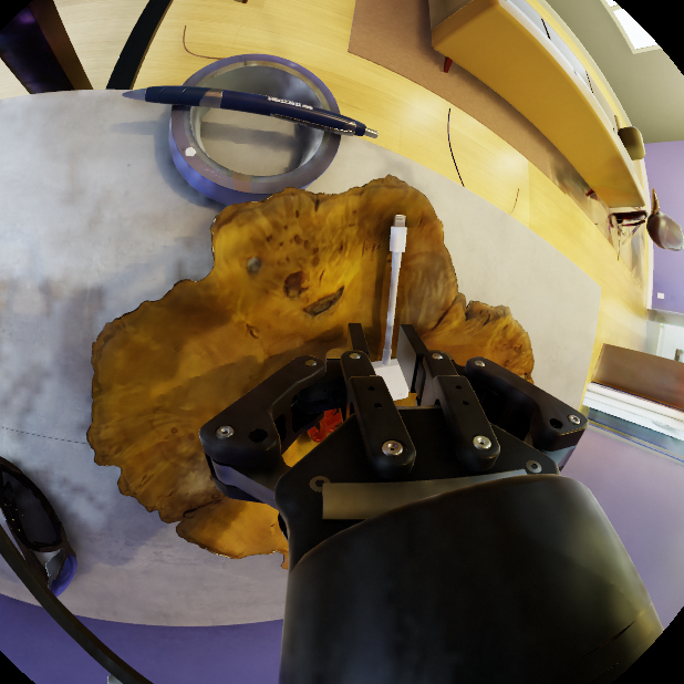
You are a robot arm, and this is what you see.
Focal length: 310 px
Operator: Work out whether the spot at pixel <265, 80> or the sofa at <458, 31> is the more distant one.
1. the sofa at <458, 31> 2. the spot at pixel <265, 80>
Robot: 1
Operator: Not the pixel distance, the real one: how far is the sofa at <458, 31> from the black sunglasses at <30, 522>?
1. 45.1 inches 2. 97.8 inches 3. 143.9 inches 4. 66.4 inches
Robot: 4
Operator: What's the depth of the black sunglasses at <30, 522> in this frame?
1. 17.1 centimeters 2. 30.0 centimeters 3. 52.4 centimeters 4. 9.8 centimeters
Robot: 4
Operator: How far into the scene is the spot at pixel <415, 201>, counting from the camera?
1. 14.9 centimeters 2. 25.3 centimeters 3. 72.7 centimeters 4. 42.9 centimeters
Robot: 1
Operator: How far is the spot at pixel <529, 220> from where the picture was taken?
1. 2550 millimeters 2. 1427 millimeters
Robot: 2
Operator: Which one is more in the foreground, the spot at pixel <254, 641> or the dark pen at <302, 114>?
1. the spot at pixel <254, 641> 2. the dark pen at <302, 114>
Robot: 2
